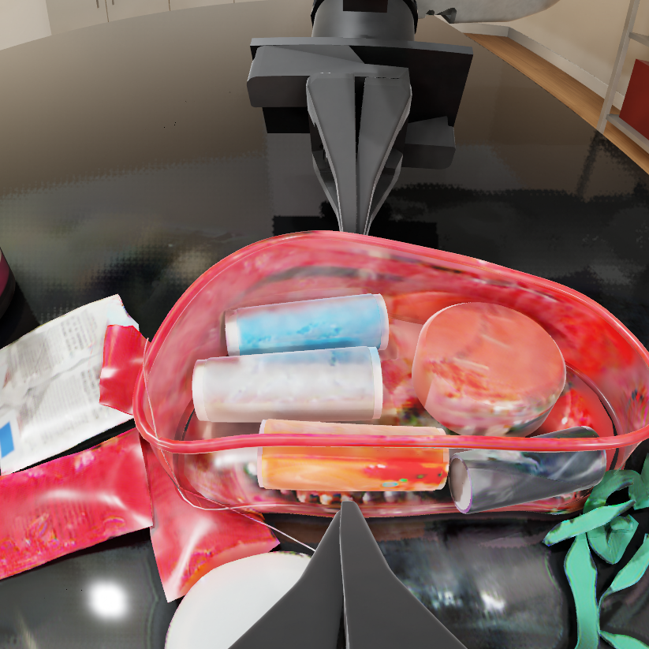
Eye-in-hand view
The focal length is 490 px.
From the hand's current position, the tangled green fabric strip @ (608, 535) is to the right.
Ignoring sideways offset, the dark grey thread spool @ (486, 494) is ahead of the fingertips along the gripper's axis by 1.6 cm.
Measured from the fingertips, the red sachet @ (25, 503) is 11.0 cm away.
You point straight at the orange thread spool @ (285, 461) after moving 1.6 cm to the left and 0.5 cm up.
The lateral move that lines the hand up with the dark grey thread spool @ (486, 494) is 3.7 cm to the right.
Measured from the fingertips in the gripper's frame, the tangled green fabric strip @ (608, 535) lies 8.3 cm to the right, 3.2 cm down and 1.9 cm forward.
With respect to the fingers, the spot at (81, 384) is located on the left.
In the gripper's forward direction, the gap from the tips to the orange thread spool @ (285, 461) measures 1.8 cm.
